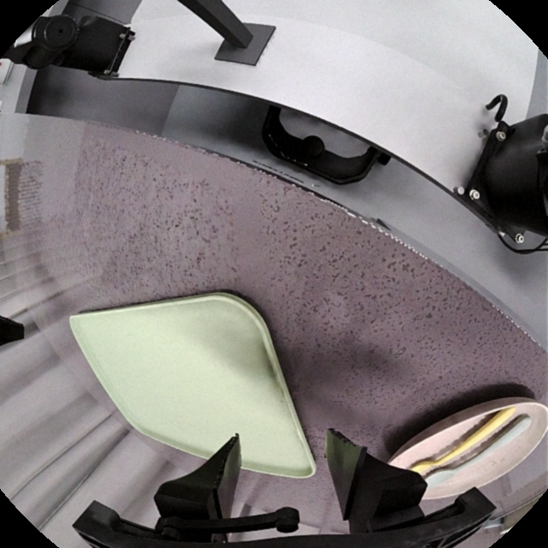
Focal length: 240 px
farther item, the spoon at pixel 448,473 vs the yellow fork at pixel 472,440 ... The spoon
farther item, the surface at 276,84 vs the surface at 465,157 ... The surface at 276,84
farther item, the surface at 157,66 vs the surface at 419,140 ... The surface at 157,66
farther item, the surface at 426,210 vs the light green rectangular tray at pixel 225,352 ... The surface at 426,210
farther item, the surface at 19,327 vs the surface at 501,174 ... The surface at 19,327
